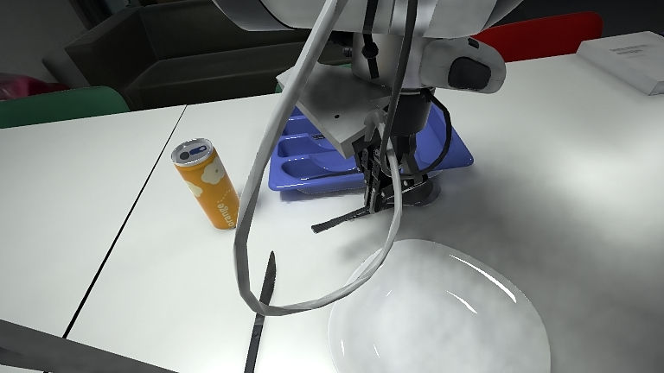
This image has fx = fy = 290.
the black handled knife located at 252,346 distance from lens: 14 inches
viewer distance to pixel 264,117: 28 inches
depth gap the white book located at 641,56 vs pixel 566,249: 11 inches
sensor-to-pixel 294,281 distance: 16 inches
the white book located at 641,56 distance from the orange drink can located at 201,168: 39 inches
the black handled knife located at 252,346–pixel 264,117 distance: 21 inches
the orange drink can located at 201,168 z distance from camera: 16 inches
